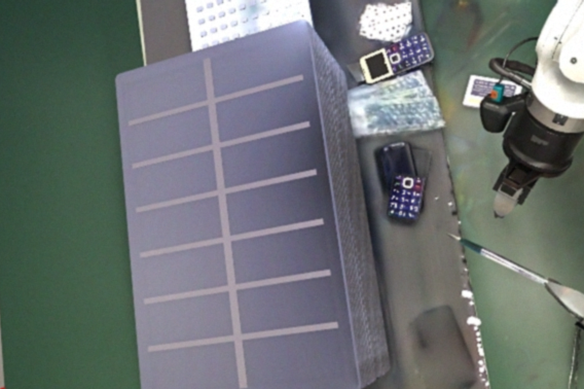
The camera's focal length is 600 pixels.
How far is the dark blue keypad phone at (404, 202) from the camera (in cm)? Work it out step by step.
Real size: about 7.6 cm
Edge pixels: (401, 221), (409, 175)
Apparent size = sqrt((409 - 401)^2 + (221 - 175)^2) = 47 px
Distance = focal length * real size / apparent size = 600 * 7.6 / 47 = 97.0 cm
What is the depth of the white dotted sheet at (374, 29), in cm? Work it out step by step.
Real size: about 6.3 cm
Edge pixels: (361, 25), (394, 35)
Apparent size = sqrt((394 - 361)^2 + (35 - 25)^2) = 34 px
Distance = focal length * real size / apparent size = 600 * 6.3 / 34 = 111.2 cm
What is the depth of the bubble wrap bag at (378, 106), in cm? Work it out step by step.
Real size: about 14.5 cm
Edge pixels: (348, 112), (435, 96)
Apparent size = sqrt((435 - 348)^2 + (112 - 96)^2) = 88 px
Distance = focal length * real size / apparent size = 600 * 14.5 / 88 = 98.9 cm
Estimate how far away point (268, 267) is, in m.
0.83
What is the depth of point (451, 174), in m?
1.00
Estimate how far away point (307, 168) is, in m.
0.83
